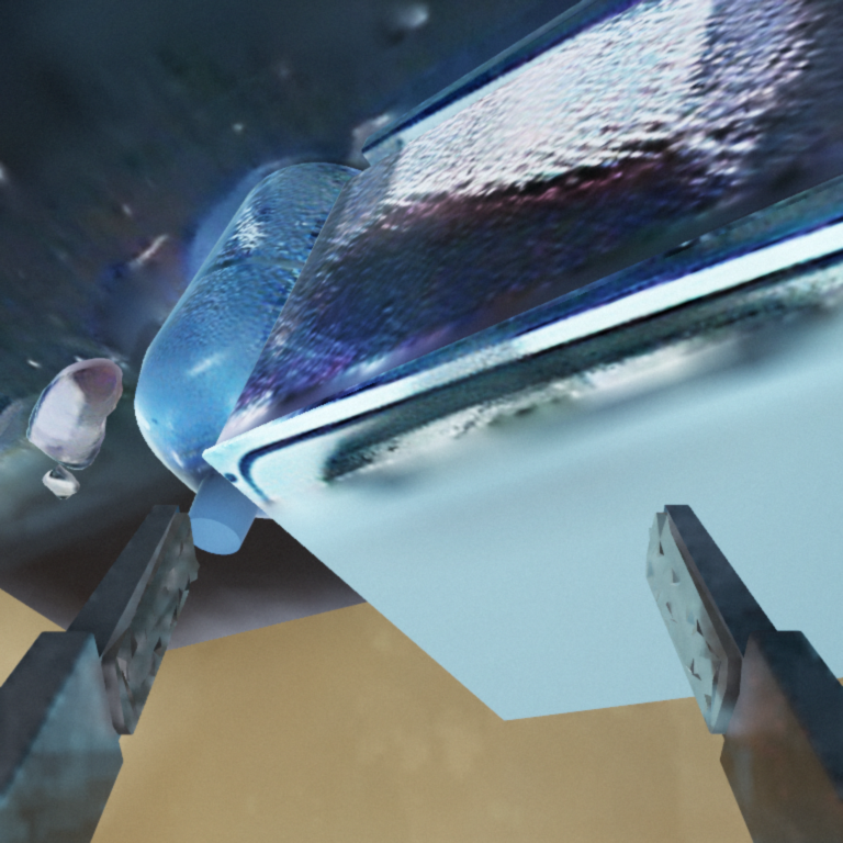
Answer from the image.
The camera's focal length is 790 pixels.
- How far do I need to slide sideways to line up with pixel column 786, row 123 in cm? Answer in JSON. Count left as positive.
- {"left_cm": -19}
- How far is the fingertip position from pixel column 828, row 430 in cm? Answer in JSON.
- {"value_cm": 37}
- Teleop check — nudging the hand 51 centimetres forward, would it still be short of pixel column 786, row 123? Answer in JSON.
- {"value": false}
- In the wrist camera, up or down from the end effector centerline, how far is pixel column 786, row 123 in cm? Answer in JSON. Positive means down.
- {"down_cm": -4}
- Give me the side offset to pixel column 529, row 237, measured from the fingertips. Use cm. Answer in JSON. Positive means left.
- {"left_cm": -7}
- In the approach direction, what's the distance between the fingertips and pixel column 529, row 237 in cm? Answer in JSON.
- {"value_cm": 37}
